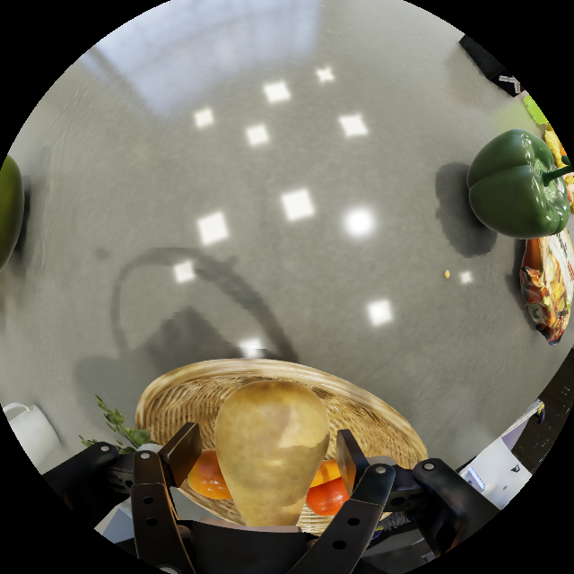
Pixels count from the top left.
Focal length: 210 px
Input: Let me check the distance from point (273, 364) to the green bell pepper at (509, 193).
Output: 17 cm
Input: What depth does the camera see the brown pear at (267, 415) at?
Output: 8 cm
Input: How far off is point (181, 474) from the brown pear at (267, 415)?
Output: 5 cm
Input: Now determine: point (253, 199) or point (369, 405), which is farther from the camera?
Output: point (253, 199)
